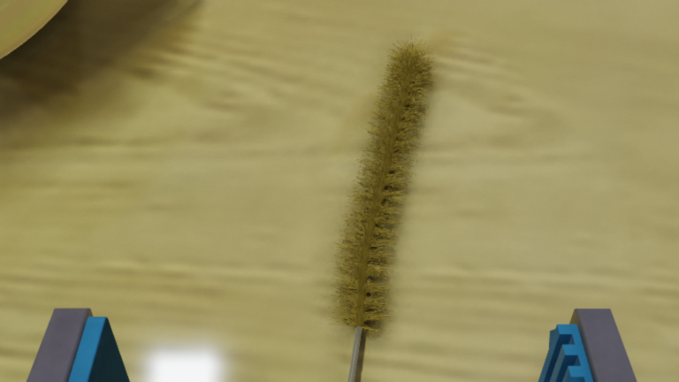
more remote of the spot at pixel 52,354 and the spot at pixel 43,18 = spot at pixel 43,18
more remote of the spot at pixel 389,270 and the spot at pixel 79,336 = spot at pixel 389,270
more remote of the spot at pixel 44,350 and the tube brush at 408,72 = tube brush at 408,72
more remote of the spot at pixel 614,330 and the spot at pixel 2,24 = spot at pixel 2,24
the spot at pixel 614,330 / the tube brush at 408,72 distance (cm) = 15.3
